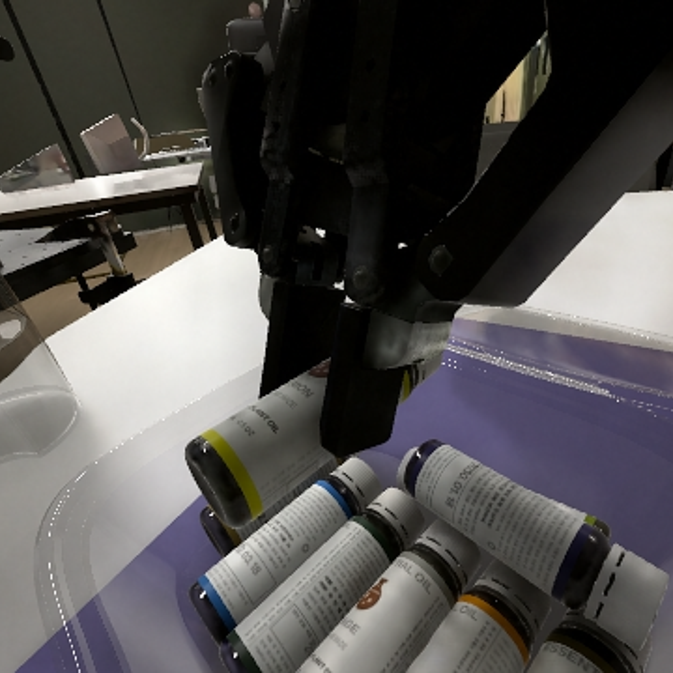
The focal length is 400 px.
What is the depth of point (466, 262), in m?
0.07
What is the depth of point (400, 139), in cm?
7.6
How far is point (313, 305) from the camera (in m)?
0.11
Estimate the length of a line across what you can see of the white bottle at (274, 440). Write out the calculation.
Actual size ≈ 2.3 cm
Endpoints: (253, 404), (300, 483)
Size in the image = sqrt((300 - 253)^2 + (483 - 404)^2) = 92 px
